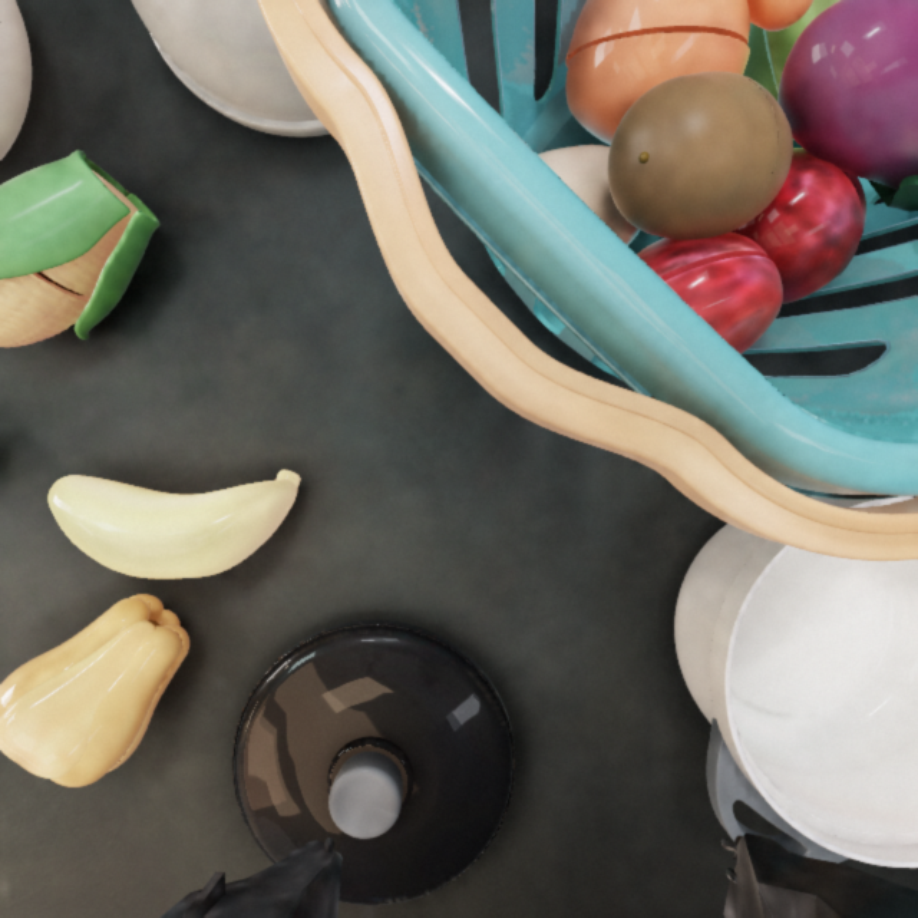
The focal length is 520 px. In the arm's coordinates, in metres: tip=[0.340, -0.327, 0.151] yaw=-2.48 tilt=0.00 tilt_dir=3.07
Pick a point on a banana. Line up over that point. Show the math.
Banana: at (154, 521)
Where the gripper would land: (478, 579)
Gap right in the picture ≈ -0.114 m
Gap up in the picture ≈ 0.029 m
Picture right, in the arm's axes = (cos(yaw), sin(yaw)) = (cos(-2.48), sin(-2.48)) = (-0.789, -0.614)
Picture up, in the arm's axes = (-sin(yaw), cos(yaw)) = (0.614, -0.789)
Move = gap right × picture right + gap up × picture up = -0.114 × (-0.789, -0.614) + 0.029 × (0.614, -0.789) = (0.108, 0.047) m
Target = tip + move = (0.340, -0.327) + (0.108, 0.047) = (0.448, -0.280) m
Length of the move = √(0.108² + 0.047²) = 0.118 m
Lined up before moving (within 0.02 m)? 0.118 ≥ 0.02, so no
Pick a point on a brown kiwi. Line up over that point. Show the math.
Brown kiwi: at (694, 174)
Where the gripper would land: (478, 579)
Gap right in the picture ≈ 0.055 m
Gap up in the picture ≈ 0.126 m
Picture right, in the arm's axes = (cos(yaw), sin(yaw)) = (cos(-2.48), sin(-2.48)) = (-0.789, -0.614)
Picture up, in the arm's axes = (-sin(yaw), cos(yaw)) = (0.614, -0.789)
Move = gap right × picture right + gap up × picture up = 0.055 × (-0.789, -0.614) + 0.126 × (0.614, -0.789) = (0.034, -0.133) m
Target = tip + move = (0.340, -0.327) + (0.034, -0.133) = (0.374, -0.460) m
Length of the move = √(0.034² + (-0.133)²) = 0.137 m
Lined up before moving (within 0.02 m)? 0.137 ≥ 0.02, so no
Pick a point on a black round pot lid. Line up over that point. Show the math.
Black round pot lid: at (422, 709)
Where the gripper would land: (478, 579)
Gap right in the picture ≈ -0.022 m
Gap up in the picture ≈ -0.046 m
Picture right, in the arm's axes = (cos(yaw), sin(yaw)) = (cos(-2.48), sin(-2.48)) = (-0.789, -0.614)
Picture up, in the arm's axes = (-sin(yaw), cos(yaw)) = (0.614, -0.789)
Move = gap right × picture right + gap up × picture up = -0.022 × (-0.789, -0.614) + (-0.046) × (0.614, -0.789) = (-0.011, 0.050) m
Target = tip + move = (0.340, -0.327) + (-0.011, 0.050) = (0.329, -0.277) m
Length of the move = √((-0.011)² + 0.050²) = 0.051 m
Lined up before moving (within 0.02 m)? 0.051 ≥ 0.02, so no
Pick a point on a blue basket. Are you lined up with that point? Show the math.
Blue basket: at (611, 311)
Where the gripper would land: (478, 579)
Gap right in the picture ≈ 0.019 m
Gap up in the picture ≈ 0.076 m
Picture right, in the arm's axes = (cos(yaw), sin(yaw)) = (cos(-2.48), sin(-2.48)) = (-0.789, -0.614)
Picture up, in the arm's axes = (-sin(yaw), cos(yaw)) = (0.614, -0.789)
Move = gap right × picture right + gap up × picture up = 0.019 × (-0.789, -0.614) + 0.076 × (0.614, -0.789) = (0.032, -0.072) m
Target = tip + move = (0.340, -0.327) + (0.032, -0.072) = (0.372, -0.399) m
Length of the move = √(0.032² + (-0.072)²) = 0.079 m
Lined up (within 0.02 m)? 0.079 ≥ 0.02, so no
